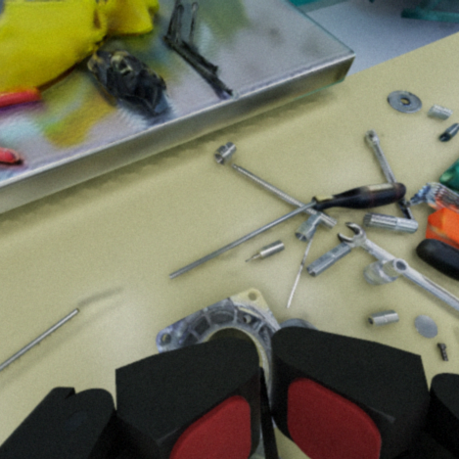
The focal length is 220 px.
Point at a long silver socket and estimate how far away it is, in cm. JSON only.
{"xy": [337, 254], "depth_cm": 22.3}
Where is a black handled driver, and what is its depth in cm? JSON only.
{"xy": [426, 250], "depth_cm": 21.8}
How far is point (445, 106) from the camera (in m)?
0.333
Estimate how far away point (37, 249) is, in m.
0.238
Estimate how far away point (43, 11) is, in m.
0.279
